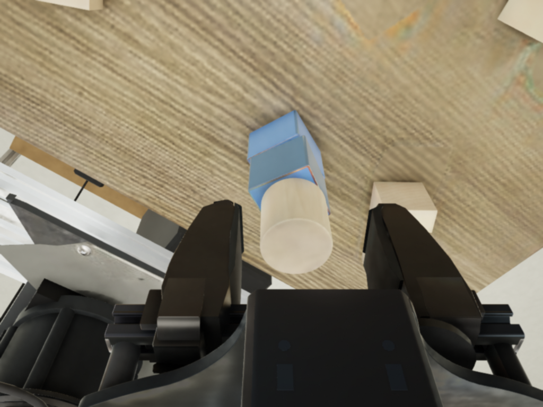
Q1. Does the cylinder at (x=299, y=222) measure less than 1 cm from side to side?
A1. no

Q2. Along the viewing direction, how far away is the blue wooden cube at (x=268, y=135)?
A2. 23.6 cm

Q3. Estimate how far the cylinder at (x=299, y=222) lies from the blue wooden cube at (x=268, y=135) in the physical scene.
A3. 7.5 cm

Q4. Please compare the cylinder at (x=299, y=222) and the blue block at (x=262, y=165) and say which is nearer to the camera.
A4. the cylinder

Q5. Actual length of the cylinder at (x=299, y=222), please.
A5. 4.1 cm

